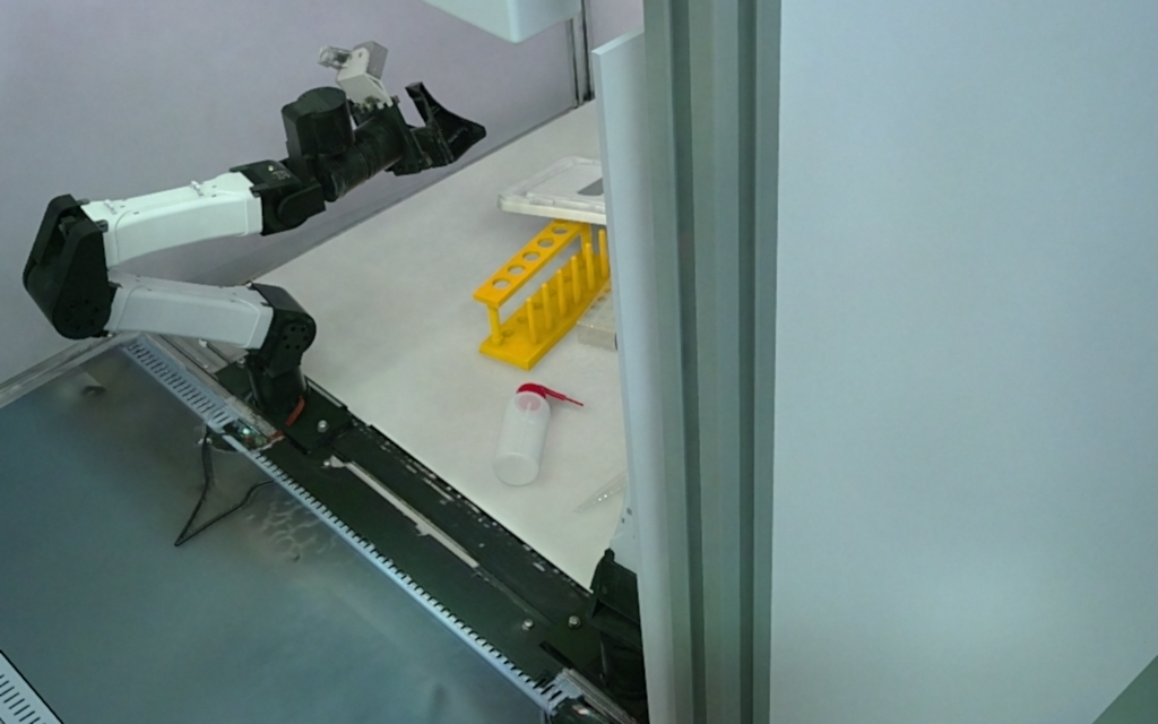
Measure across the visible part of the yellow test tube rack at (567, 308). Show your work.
Real size ~ 22.8 cm
Edge pixels: (479, 353), (603, 229)
Apparent size = sqrt((603 - 479)**2 + (353 - 229)**2) = 175 px
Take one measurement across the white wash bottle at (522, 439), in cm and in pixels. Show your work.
Real size ~ 5.3 cm
Edge pixels: (498, 434), (544, 444)
Apparent size = sqrt((544 - 498)**2 + (444 - 434)**2) = 47 px
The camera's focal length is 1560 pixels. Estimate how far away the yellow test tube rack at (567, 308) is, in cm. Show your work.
Depth = focal length * real size / apparent size = 1560 * 22.8 / 175 = 203.2 cm
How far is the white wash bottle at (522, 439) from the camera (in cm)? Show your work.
Depth = focal length * real size / apparent size = 1560 * 5.3 / 47 = 175.9 cm
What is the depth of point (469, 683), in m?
1.55
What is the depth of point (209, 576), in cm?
168.7
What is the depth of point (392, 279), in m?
2.09
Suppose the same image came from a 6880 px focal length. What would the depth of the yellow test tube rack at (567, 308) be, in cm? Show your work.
Depth = focal length * real size / apparent size = 6880 * 22.8 / 175 = 896.4 cm
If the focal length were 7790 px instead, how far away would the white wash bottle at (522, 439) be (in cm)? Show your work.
Depth = focal length * real size / apparent size = 7790 * 5.3 / 47 = 878.4 cm
